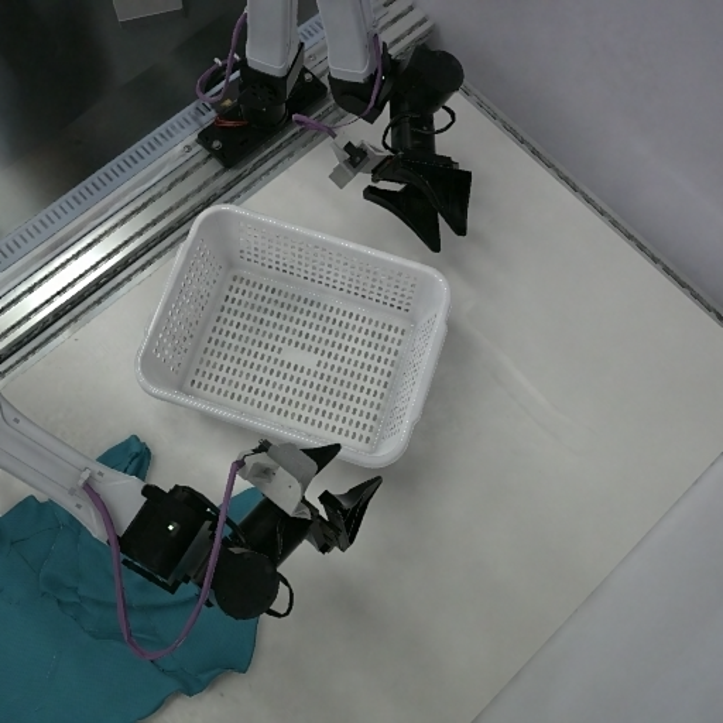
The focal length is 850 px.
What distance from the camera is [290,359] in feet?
3.71

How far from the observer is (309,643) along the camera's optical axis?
1.02 metres

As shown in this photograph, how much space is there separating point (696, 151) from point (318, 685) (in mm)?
811

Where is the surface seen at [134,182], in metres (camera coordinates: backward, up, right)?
(-1.203, 0.252, -0.320)

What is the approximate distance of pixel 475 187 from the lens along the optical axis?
1234 mm

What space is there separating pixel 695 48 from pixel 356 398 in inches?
22.92

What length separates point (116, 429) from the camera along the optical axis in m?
1.09

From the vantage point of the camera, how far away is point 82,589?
1018 mm

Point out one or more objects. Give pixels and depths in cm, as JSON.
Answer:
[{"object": "white plastic basket", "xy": [177, 389], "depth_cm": 110.1}]

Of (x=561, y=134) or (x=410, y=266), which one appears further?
(x=561, y=134)

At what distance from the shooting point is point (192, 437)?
1095 millimetres

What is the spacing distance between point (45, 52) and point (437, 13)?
593mm

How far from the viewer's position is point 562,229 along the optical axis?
47.95 inches

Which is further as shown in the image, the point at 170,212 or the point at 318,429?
the point at 170,212

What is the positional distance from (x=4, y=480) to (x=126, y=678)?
11.37 inches

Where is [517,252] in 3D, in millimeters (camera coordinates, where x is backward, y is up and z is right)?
(-1203, 155, 220)

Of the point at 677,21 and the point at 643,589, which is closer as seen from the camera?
the point at 643,589

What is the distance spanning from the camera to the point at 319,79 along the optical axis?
1.26 metres
